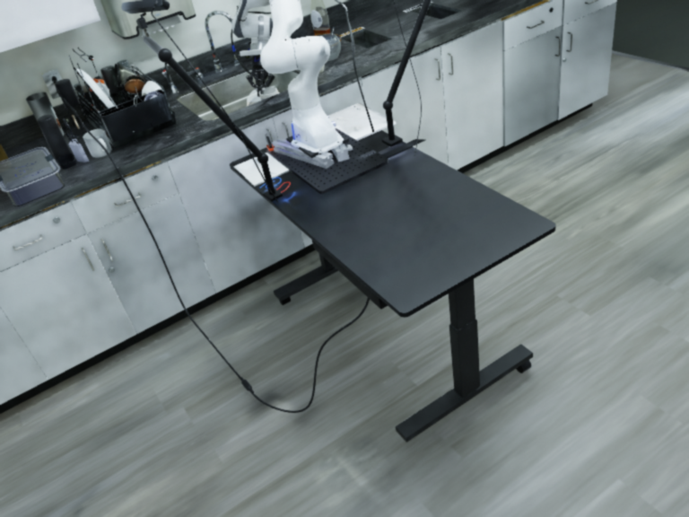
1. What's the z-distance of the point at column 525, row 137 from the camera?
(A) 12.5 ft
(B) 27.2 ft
(A) 12.5 ft
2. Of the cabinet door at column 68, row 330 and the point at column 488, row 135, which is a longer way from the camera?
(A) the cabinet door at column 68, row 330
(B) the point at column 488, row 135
(B) the point at column 488, row 135
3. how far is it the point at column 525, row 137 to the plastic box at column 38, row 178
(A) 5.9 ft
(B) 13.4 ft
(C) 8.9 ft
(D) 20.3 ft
(C) 8.9 ft
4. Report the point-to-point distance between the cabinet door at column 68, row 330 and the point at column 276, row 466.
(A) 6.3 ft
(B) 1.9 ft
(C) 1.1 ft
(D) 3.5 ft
(D) 3.5 ft
